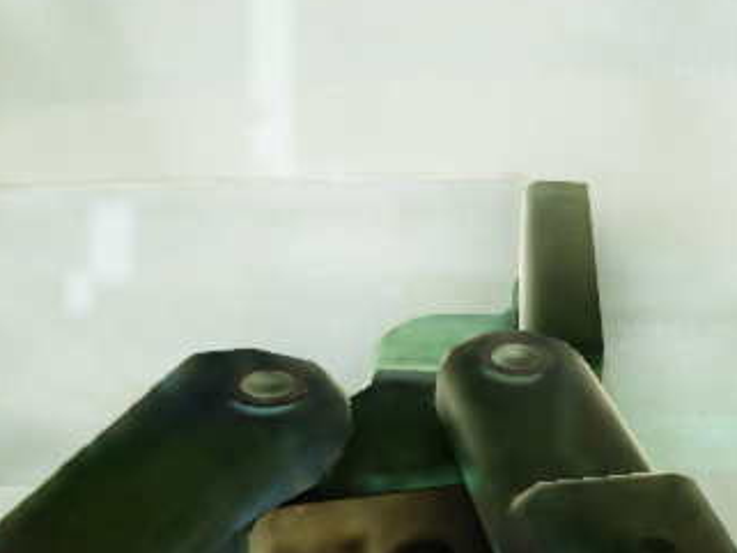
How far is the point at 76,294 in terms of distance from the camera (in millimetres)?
187

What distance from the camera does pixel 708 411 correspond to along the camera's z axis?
6.15 inches

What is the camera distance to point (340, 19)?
0.185 meters

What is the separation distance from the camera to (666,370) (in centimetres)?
15.9

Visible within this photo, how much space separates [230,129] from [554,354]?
7.1 cm

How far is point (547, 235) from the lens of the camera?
0.146 meters

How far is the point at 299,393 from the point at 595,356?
0.026m

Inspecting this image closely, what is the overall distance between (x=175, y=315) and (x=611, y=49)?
0.058 m

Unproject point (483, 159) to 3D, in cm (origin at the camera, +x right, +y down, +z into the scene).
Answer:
(1.3, -1.3, 17.4)

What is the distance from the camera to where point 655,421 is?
0.157 meters

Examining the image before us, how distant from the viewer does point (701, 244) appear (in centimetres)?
16.5

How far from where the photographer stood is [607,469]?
106 mm

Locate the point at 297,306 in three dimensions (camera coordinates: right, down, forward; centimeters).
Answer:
(-0.8, 0.3, 18.2)

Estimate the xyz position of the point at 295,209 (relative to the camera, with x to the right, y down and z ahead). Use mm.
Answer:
(-8, -7, 179)

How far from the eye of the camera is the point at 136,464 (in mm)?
107

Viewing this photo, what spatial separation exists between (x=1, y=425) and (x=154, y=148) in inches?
1.49
